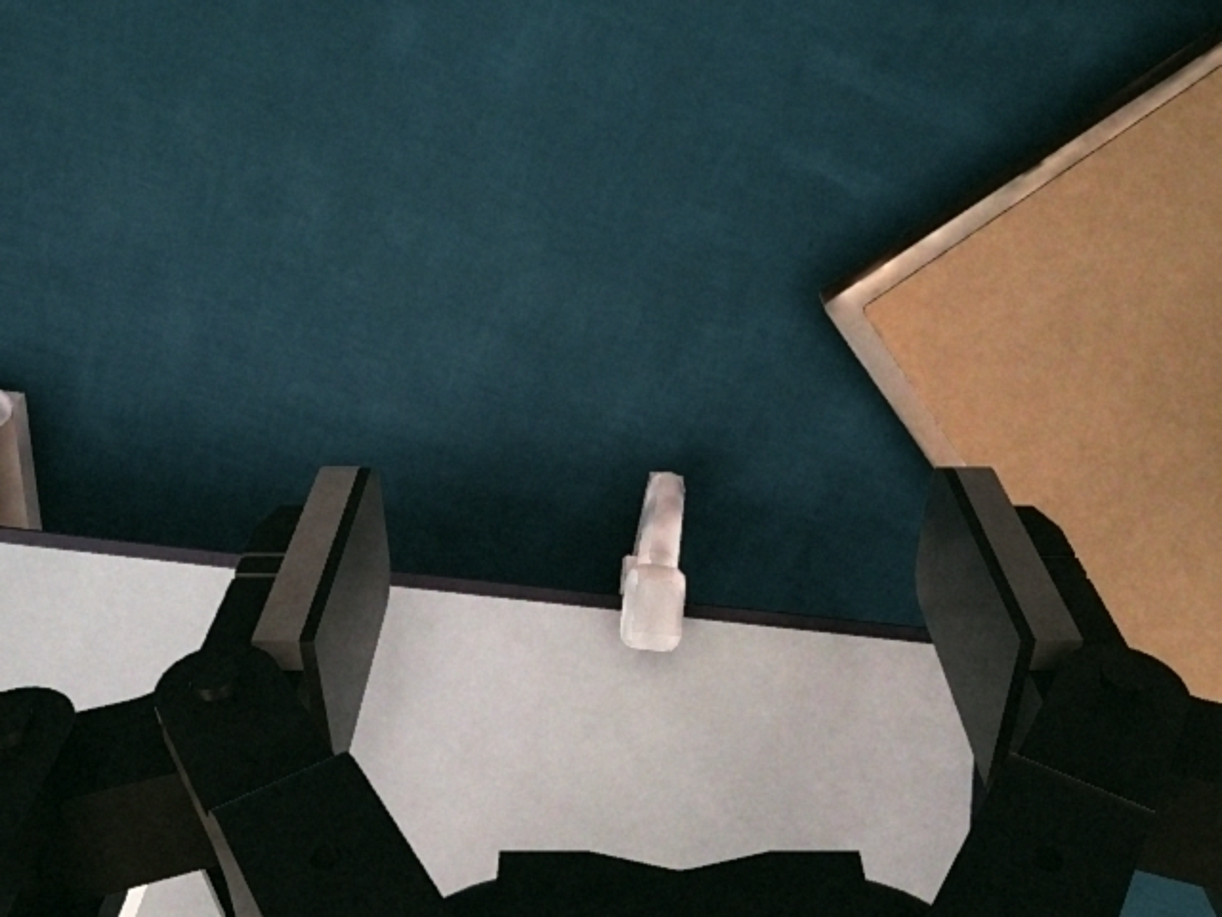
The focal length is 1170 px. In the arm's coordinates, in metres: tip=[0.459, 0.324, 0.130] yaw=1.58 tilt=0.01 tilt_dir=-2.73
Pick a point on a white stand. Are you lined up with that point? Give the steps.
White stand: pixel (653, 575)
Going straight down, the gripper lands at: (642, 268)
Error right in the picture ~ 0.002 m
Error up in the picture ~ -0.043 m
Picture right, in the arm's axes = (cos(yaw), sin(yaw)) = (cos(1.58), sin(1.58)) = (-0.009, 1.000)
Picture up, in the arm's axes = (-sin(yaw), cos(yaw)) = (-1.000, -0.009)
Move = error right * picture right + error up * picture up = 0.002 * (-0.009, 1.000) + (-0.043) * (-1.000, -0.009) = (0.043, 0.002) m
New position = tip + move = (0.459, 0.324) + (0.043, 0.002) = (0.502, 0.326) m
Length of the move = sqrt(0.043**2 + 0.002**2) = 0.043 m
Lined up (within 0.02 m)? 0.043 >= 0.02, so no
